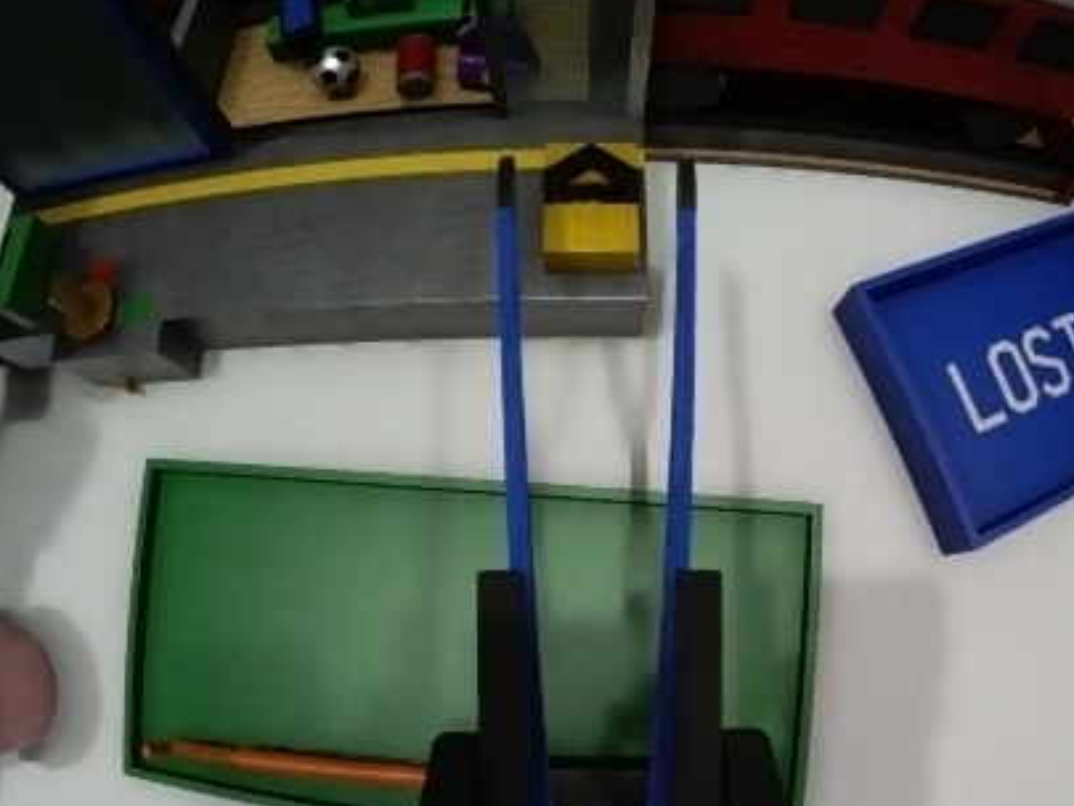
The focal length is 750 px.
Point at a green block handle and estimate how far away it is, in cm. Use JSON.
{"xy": [41, 253], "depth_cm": 19.7}
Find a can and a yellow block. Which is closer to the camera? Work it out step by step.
Can: pixel (407, 70), depth ≈ 27.0 cm
Yellow block: pixel (595, 194), depth ≈ 22.7 cm
Comparison: 22.7 < 27.0
Closer: yellow block
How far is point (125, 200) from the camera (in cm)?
24.7
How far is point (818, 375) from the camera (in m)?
0.274
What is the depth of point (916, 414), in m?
0.245
